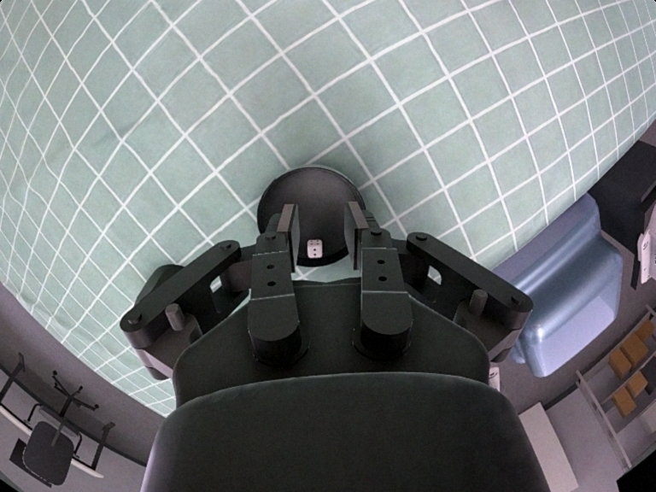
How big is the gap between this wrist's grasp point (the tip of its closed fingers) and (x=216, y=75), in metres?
0.134

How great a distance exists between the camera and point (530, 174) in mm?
206

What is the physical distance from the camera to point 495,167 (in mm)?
205

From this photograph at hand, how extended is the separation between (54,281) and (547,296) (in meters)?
0.697

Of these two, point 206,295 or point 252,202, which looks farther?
point 252,202

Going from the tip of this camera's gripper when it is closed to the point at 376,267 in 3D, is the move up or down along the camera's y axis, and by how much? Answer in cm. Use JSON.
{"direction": "down", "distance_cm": 1.9}

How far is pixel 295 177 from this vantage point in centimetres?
20.3

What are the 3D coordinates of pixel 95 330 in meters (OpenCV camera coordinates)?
(-0.332, 0.121, 0.293)

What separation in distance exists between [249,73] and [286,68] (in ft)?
0.086

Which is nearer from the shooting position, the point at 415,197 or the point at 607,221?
the point at 415,197

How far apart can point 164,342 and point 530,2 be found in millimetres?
329

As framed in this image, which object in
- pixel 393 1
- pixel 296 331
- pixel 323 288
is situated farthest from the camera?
pixel 393 1

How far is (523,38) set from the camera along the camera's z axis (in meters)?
0.148

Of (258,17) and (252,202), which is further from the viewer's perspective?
(252,202)

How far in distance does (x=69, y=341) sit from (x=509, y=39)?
2.234 ft

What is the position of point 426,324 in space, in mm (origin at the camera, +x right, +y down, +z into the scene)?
(27, 21, 71)

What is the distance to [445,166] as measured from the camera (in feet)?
0.673

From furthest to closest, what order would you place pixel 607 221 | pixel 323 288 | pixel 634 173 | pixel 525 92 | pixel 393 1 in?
pixel 607 221 > pixel 634 173 > pixel 525 92 > pixel 393 1 > pixel 323 288

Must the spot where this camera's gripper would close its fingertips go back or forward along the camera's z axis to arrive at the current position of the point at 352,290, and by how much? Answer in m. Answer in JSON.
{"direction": "back", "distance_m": 0.069}

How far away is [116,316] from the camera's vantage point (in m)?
0.278

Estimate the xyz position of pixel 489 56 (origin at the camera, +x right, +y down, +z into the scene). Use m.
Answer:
(0.126, -0.148, 0.160)

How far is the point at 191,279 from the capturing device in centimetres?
8.9

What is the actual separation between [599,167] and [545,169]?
0.325ft

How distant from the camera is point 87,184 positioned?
0.636 ft

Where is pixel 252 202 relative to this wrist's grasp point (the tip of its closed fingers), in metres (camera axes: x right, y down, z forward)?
(-0.057, -0.022, 0.063)

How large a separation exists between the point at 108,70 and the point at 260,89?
0.138m

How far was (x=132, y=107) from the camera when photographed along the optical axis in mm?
168
